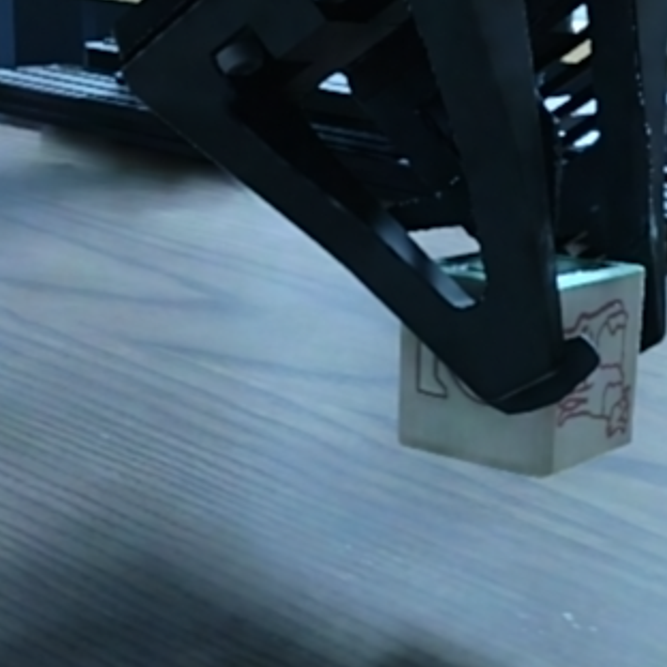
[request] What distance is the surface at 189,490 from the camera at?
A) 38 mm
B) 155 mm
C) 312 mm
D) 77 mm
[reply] C) 312 mm
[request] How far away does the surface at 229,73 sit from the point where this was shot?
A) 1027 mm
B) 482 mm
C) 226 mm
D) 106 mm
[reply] C) 226 mm
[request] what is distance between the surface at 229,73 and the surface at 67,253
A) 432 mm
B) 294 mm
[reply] B) 294 mm
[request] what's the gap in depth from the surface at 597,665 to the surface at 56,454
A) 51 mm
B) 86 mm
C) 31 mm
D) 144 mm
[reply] B) 86 mm
